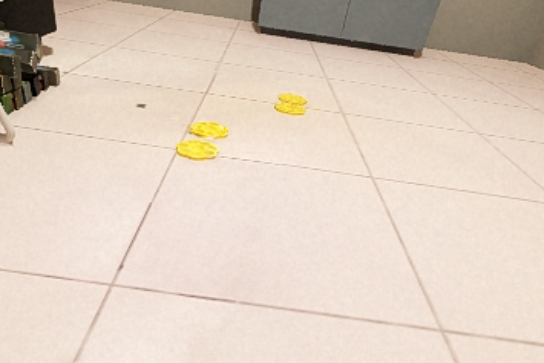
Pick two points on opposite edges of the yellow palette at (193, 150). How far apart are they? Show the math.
Real span ≈ 9.1 cm
Opposite edges: (176, 150), (219, 150)
Span in pixels = 219 - 176 = 43 px
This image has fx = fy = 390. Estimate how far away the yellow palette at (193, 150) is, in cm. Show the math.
Distance = focal length × real span / span in pixels = 390 × 9.1 / 43 = 82.5 cm
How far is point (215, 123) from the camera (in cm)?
96.2
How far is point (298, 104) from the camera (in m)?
1.17
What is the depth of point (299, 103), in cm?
118.5
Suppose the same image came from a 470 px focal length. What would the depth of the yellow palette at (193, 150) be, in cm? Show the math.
Distance = focal length × real span / span in pixels = 470 × 9.1 / 43 = 99.5 cm
